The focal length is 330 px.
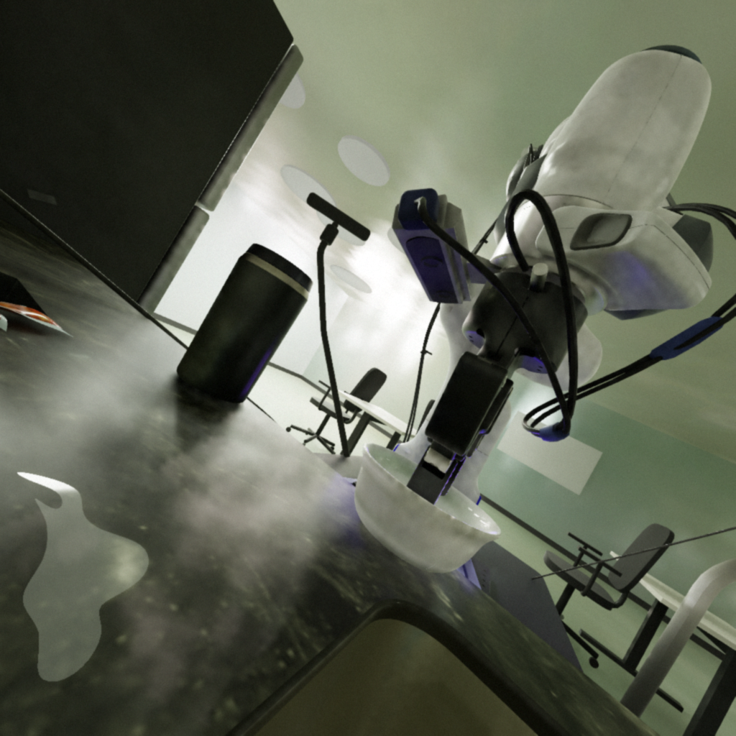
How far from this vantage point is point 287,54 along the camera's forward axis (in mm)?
1047

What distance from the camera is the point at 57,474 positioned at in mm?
134

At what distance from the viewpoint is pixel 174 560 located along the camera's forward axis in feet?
0.41

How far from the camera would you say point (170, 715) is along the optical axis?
82 mm

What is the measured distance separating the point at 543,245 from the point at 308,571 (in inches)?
9.16

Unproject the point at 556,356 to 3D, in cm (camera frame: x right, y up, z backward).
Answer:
(12.7, 0.8, -22.3)

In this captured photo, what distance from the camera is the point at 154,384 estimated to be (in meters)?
0.29

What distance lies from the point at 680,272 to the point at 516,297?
80 millimetres

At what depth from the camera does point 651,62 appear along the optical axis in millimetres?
215

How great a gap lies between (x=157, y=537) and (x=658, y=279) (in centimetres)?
26.9

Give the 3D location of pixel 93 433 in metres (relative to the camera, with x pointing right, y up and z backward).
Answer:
(-0.143, -0.034, -0.173)

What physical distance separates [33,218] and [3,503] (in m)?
0.51

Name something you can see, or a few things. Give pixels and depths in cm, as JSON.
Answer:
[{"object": "black cylindrical canister", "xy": [263, 322], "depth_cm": 34.1}, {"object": "white bowl", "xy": [388, 474], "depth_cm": 21.6}]

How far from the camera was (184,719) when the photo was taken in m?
0.08

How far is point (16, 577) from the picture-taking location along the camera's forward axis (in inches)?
3.61

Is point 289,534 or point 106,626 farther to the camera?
point 289,534

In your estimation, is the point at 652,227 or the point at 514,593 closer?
the point at 652,227
